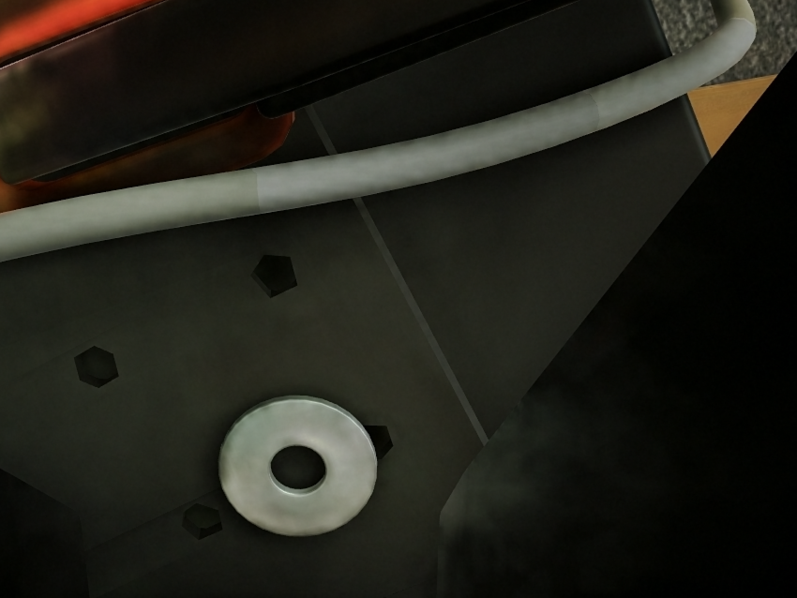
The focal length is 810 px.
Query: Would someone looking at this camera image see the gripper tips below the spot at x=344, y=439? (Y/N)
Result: Y.
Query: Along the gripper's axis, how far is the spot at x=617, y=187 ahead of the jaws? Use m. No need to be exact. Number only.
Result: 0.04
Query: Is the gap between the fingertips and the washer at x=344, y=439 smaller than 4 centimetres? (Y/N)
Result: Y.
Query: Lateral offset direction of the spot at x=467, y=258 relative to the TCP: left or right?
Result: right
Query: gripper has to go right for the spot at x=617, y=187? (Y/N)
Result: Y.
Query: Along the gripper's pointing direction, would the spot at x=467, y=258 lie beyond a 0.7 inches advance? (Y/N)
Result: Y.
